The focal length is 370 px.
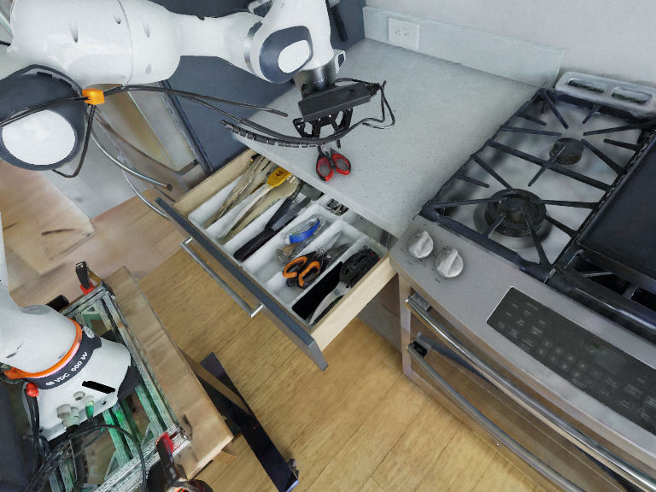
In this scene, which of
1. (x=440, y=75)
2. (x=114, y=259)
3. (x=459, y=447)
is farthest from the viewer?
(x=114, y=259)

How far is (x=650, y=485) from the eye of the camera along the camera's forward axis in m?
0.602

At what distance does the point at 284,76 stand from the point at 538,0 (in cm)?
72.2

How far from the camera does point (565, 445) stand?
0.856 metres

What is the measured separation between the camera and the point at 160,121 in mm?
1024

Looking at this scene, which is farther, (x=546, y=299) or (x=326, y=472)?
(x=326, y=472)

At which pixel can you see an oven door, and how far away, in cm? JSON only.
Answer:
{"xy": [539, 455], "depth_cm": 102.6}

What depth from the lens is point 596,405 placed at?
0.576 meters

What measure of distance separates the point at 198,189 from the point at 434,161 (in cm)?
69.3

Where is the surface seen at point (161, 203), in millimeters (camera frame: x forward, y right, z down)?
(1083, -481, -122)

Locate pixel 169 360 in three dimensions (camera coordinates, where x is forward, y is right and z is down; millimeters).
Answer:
(879, -372, 270)

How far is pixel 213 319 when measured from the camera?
5.982ft

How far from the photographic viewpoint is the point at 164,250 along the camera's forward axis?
2151mm

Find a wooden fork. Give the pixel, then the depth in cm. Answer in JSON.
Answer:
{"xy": [273, 196], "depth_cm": 111.0}

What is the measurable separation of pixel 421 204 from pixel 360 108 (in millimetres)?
427

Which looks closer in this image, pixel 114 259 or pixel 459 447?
pixel 459 447

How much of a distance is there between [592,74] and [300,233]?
2.779ft

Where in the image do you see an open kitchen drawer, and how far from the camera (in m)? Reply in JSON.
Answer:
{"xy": [248, 286], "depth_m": 0.861}

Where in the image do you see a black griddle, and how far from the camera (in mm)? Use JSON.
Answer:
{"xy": [610, 238], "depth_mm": 656}

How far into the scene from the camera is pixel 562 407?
614 mm

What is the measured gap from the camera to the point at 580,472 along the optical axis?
2.973 ft
